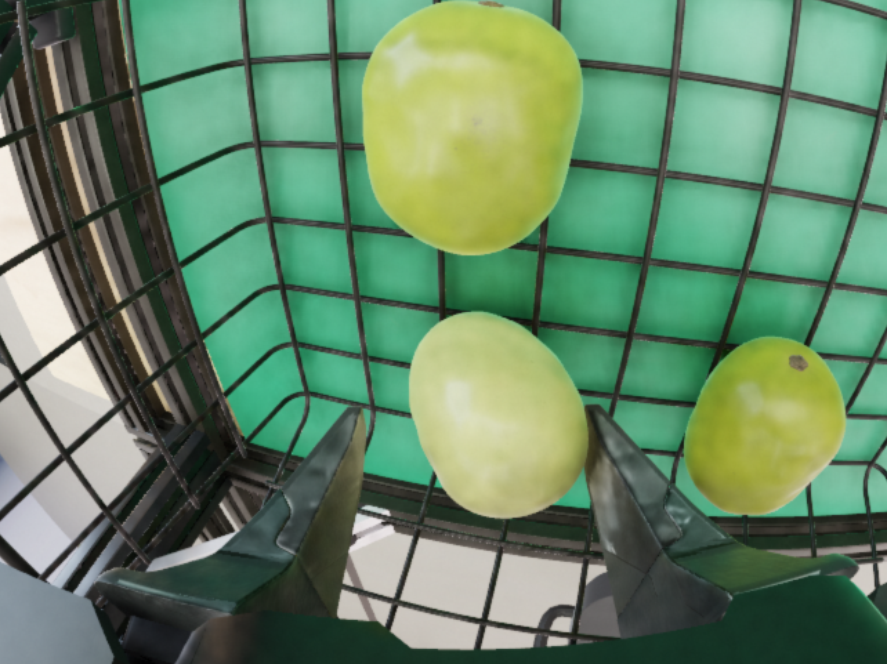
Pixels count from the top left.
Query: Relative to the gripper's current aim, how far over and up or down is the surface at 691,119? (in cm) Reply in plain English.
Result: Needs 5.2cm right and 7.6cm up to point at the surface at 691,119.
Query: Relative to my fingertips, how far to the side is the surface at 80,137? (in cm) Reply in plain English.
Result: My estimate is 13.8cm left.
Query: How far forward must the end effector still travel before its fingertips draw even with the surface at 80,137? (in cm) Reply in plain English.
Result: 5.3cm along the approach axis.
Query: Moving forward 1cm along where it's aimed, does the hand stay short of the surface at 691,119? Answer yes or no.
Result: Yes.
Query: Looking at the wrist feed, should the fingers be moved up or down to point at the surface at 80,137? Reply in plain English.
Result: It's up.
